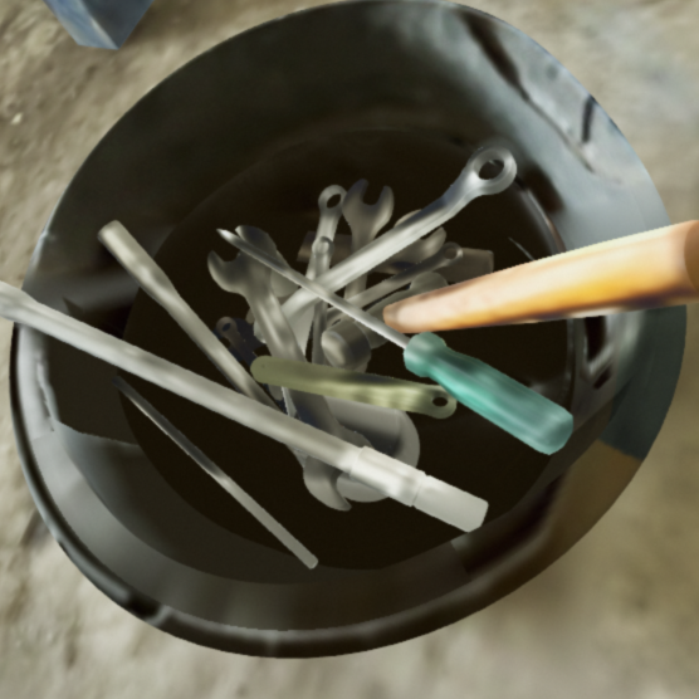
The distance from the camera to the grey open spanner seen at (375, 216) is forty-three centimetres.
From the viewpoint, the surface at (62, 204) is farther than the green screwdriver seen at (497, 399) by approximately seven centimetres.
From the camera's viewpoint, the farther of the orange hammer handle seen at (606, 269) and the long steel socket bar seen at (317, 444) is the long steel socket bar.
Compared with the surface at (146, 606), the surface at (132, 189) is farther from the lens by fourteen centimetres.
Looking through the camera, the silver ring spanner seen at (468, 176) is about thirty-seven centimetres away.
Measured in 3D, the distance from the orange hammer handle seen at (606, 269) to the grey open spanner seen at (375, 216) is twenty-one centimetres.
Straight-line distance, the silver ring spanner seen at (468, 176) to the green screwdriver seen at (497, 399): thirteen centimetres.
